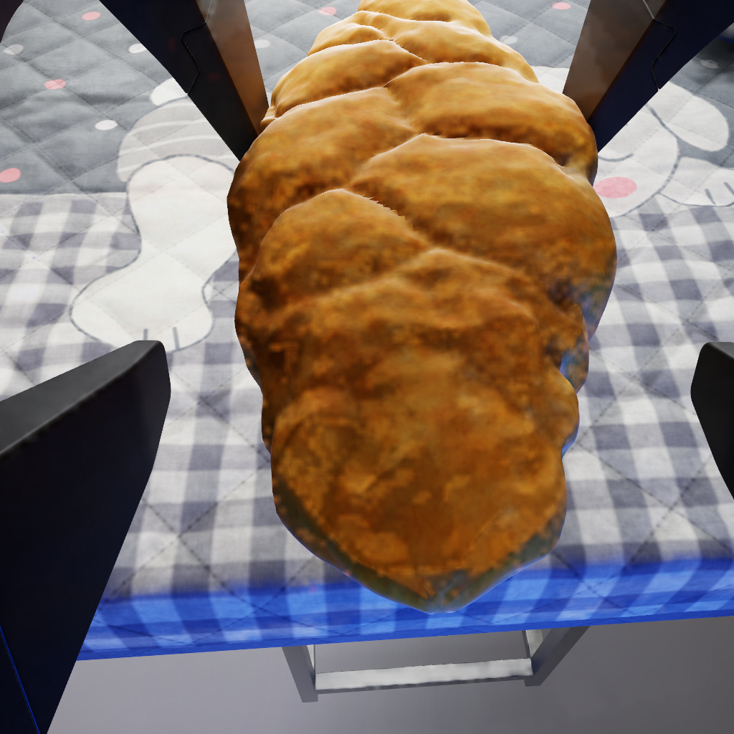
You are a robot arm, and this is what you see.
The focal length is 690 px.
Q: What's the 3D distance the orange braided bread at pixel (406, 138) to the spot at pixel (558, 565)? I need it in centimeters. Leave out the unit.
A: 12.2
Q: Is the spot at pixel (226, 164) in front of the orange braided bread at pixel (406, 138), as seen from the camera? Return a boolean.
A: False
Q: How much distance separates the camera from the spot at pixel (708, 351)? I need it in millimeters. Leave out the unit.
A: 108
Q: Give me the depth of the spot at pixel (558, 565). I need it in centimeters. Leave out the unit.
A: 19.2
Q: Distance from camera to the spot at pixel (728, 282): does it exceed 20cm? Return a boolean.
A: True
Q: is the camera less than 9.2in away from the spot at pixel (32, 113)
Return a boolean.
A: False
